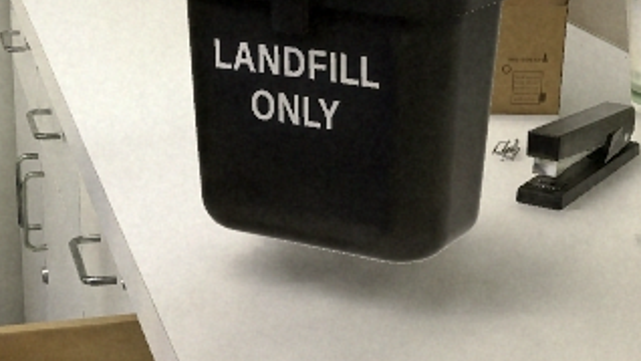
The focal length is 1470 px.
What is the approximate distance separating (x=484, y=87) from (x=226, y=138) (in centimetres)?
16.1

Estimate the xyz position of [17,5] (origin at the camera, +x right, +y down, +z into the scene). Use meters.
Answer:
(-0.377, -0.218, 1.824)

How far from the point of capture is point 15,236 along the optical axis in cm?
243.7

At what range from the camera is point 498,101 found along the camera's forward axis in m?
1.305

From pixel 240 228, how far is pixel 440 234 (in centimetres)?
13.1

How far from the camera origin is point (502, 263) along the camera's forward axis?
975 mm

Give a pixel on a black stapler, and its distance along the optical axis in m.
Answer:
[585,152], 1.118 m

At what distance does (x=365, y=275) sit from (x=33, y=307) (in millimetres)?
1393

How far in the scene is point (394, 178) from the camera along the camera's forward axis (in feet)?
2.793

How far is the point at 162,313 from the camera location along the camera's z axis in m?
0.889

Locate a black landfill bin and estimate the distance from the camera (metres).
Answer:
[361, 132], 0.852 metres

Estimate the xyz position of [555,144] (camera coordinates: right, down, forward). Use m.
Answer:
(0.170, -0.026, 1.061)

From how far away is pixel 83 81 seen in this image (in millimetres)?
1397

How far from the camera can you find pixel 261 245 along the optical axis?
39.34 inches

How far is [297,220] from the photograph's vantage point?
0.893 m
